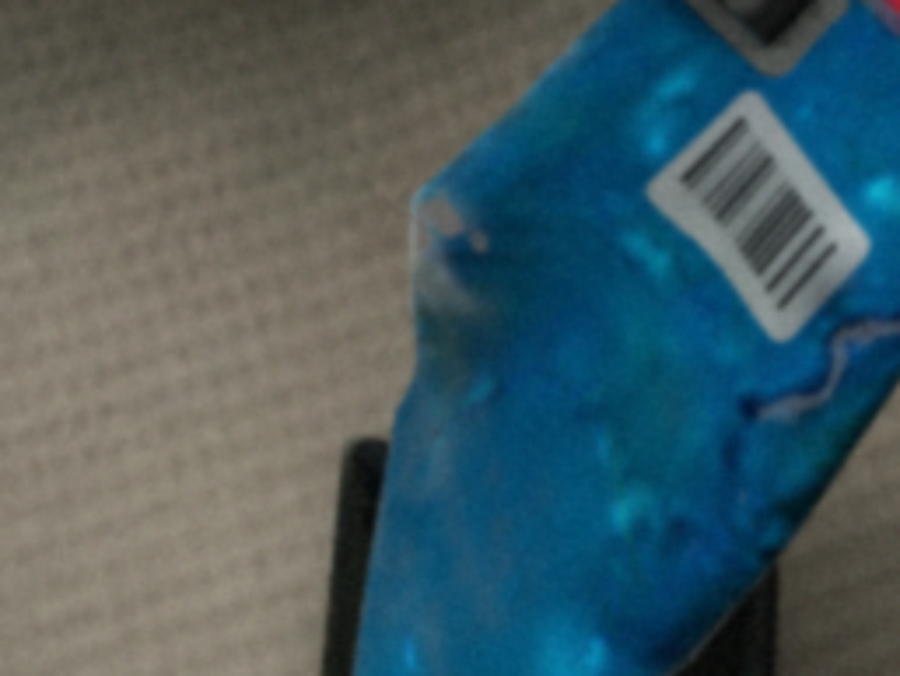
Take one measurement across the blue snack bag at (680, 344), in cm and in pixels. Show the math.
True size ≈ 9.9 cm
Endpoints: (458, 154), (836, 478)
Size in the image = √((836 - 458)² + (478 - 154)²) = 498 px
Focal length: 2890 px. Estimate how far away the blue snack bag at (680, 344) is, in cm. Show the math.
Depth = focal length × true size / size in the image = 2890 × 9.9 / 498 = 57.5 cm
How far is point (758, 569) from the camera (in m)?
0.535
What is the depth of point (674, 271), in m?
0.553
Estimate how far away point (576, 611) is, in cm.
55.2
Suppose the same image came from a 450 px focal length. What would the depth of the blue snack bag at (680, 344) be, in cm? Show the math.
Depth = focal length × true size / size in the image = 450 × 9.9 / 498 = 8.9 cm
